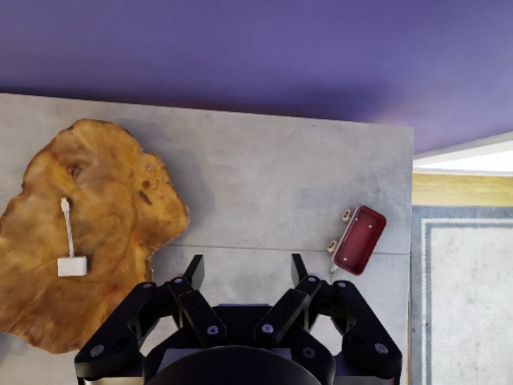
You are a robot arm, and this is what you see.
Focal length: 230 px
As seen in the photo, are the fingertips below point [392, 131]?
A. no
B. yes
B.
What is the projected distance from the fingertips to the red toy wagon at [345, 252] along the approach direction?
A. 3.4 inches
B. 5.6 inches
B.
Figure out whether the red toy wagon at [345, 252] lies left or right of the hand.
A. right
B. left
A.
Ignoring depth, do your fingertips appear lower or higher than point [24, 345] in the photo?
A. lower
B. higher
B.
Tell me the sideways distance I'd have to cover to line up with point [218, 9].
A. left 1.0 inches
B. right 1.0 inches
A.
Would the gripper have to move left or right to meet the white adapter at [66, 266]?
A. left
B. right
A.
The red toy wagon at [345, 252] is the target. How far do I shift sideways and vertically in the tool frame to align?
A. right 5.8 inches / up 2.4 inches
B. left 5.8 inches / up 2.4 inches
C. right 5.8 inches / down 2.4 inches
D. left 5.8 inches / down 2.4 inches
C.
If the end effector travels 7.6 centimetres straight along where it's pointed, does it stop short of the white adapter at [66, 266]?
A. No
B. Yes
B.
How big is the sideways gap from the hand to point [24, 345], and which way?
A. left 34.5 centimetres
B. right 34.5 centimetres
A.
